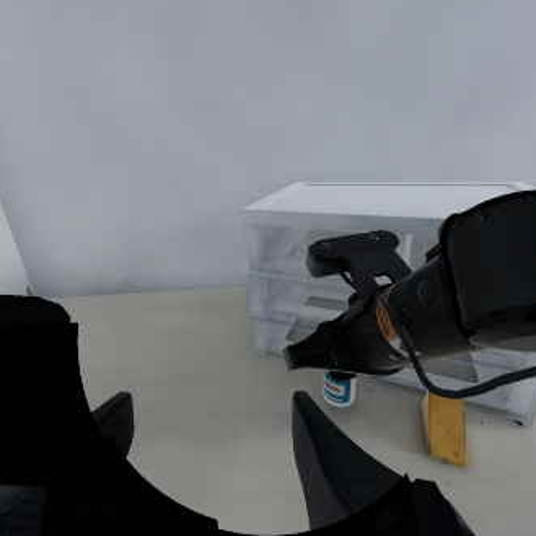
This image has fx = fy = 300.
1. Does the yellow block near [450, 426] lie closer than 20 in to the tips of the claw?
Yes
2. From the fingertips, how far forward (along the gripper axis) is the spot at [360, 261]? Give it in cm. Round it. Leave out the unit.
13
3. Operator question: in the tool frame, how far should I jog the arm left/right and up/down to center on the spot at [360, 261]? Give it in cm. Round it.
11 to the right and 4 up
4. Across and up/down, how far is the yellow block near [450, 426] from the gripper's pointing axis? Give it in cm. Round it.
23 to the right and 14 down
